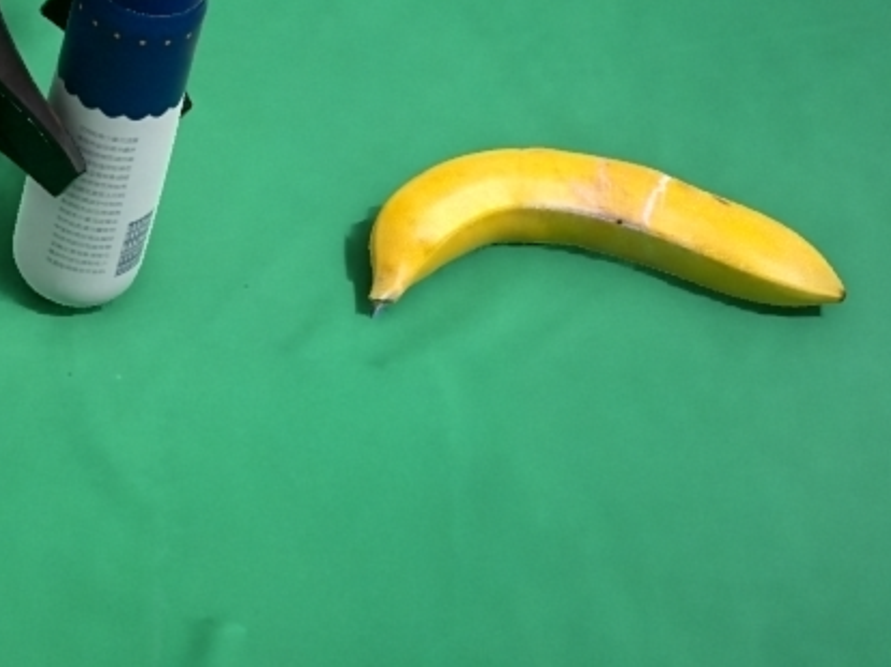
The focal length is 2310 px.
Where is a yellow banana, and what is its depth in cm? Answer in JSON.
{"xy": [534, 203], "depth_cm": 89.5}
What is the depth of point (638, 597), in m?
0.81
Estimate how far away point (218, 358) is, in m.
0.87
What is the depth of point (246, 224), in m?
0.92
